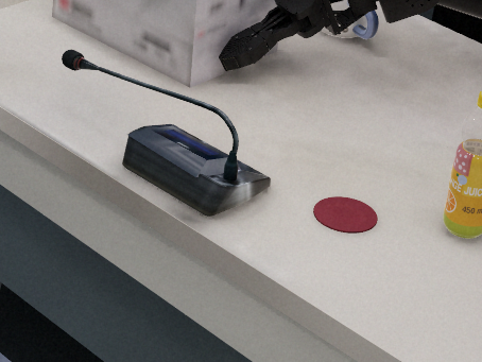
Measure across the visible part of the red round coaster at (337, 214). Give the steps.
True size ≈ 9.1 cm
Opposite edges: (313, 209), (377, 220)
Size in the image = sqrt((377 - 313)^2 + (220 - 209)^2) = 65 px
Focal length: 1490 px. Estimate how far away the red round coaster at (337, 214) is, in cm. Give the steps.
Depth = focal length * true size / size in the image = 1490 * 9.1 / 65 = 208.6 cm
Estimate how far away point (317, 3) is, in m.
2.38
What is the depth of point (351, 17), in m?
2.45
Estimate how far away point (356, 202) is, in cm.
212.0
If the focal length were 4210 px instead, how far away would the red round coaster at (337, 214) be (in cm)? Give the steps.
Depth = focal length * true size / size in the image = 4210 * 9.1 / 65 = 589.4 cm
